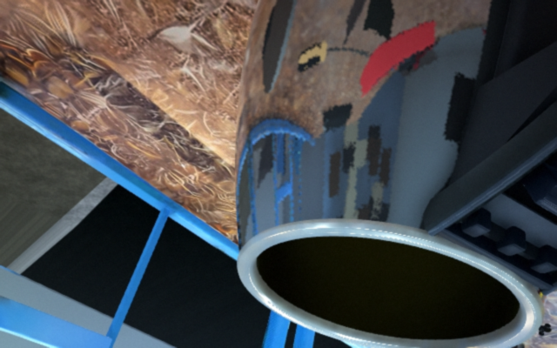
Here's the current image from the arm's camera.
The spot at x=330, y=177 is at a depth of 13 centimeters.
Straight-line distance, the spot at x=306, y=71 to the spot at x=452, y=328: 12 centimeters.
From where the picture was taken, the spot at x=452, y=328 is about 19 centimeters away.
The camera depth at the spot at x=389, y=162 is 13 centimeters.
